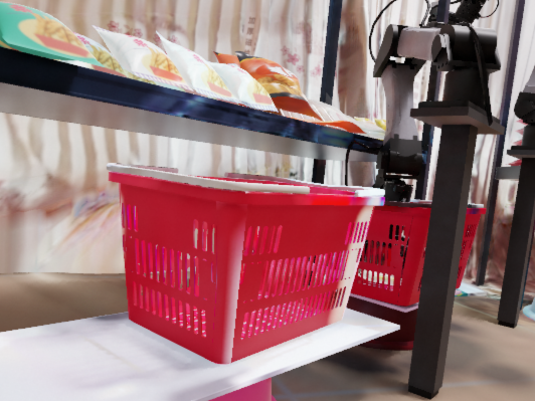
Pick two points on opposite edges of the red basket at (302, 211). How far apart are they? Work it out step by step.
Physical size ≈ 33.7 cm
Opposite edges: (123, 259), (353, 279)
Size in the image = √((353 - 123)² + (279 - 259)²) = 231 px
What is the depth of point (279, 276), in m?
0.555
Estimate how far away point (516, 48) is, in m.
1.694
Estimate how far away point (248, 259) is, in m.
0.504
